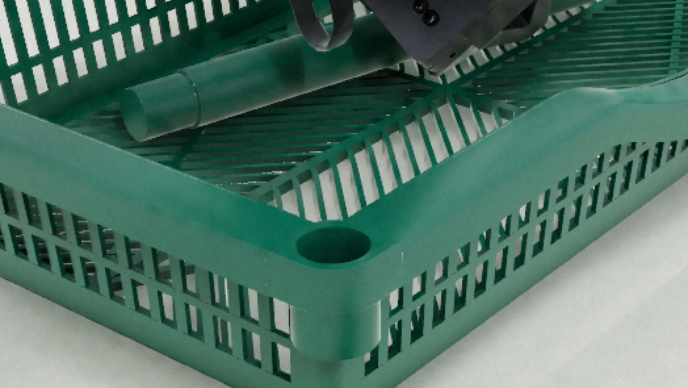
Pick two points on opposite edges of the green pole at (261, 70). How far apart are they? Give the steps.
True size: about 2.0 cm
Opposite edges: (254, 47), (272, 103)
Size in the image = sqrt((272 - 254)^2 + (103 - 47)^2) = 59 px
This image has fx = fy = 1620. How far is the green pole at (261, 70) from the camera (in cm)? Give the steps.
Distance from the camera = focal length * true size / size in the image = 1620 * 2.0 / 59 = 54.9 cm
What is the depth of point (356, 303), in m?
0.35
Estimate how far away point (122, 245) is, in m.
0.42
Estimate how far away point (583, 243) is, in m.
0.48
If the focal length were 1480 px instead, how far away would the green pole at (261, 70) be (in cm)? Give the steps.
Distance from the camera = focal length * true size / size in the image = 1480 * 2.0 / 59 = 50.2 cm
